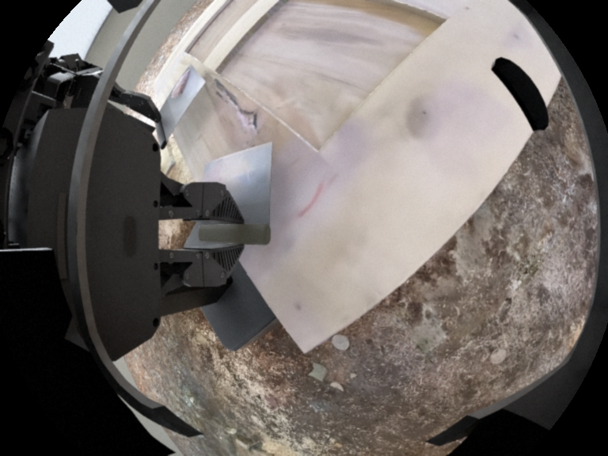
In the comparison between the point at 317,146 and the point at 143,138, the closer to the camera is the point at 143,138.
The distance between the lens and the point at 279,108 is 22.6 cm.
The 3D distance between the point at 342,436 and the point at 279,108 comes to 154.7 cm.
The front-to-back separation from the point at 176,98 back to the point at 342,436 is 57.9 cm.
